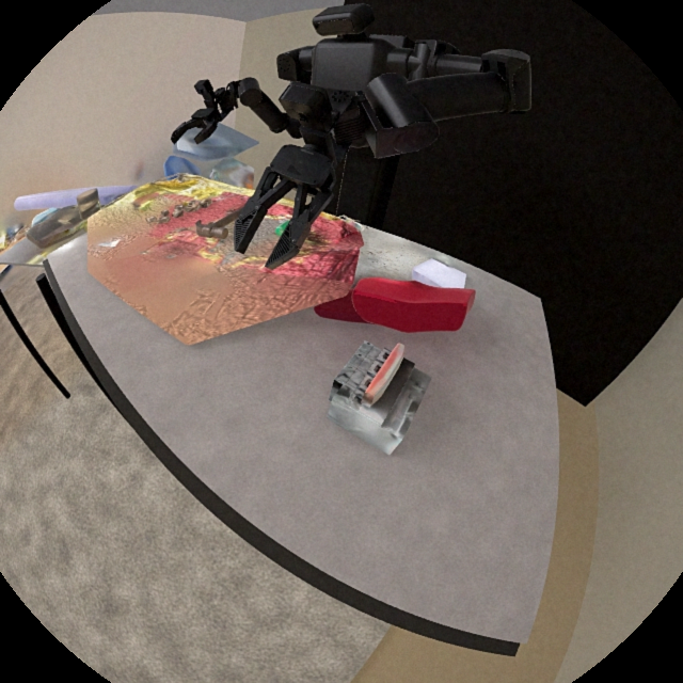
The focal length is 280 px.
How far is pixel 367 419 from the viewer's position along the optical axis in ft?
0.95

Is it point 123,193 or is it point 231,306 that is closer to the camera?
point 231,306

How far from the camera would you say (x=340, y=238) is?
0.67m

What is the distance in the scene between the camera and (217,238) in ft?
1.95

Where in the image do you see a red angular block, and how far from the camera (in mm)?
(397, 314), 405 mm

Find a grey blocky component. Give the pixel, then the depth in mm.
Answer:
(369, 404), 289 mm

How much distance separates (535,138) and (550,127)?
123mm

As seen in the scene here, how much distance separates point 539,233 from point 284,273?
5.374 feet

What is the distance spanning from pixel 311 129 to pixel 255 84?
2.374 ft

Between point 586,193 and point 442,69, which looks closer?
point 442,69

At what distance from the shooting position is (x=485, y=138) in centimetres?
119.3

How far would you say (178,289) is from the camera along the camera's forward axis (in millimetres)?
449

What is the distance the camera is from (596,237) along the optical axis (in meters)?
1.12

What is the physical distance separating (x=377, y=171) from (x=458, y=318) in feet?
2.47

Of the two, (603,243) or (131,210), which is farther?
(603,243)

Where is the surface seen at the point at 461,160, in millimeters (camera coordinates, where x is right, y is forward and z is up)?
(719, 1354, 1083)

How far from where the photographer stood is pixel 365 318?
422mm

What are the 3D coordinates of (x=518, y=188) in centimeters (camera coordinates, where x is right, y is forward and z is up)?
(103.2, 126.5, 89.5)

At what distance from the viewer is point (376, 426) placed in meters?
0.29
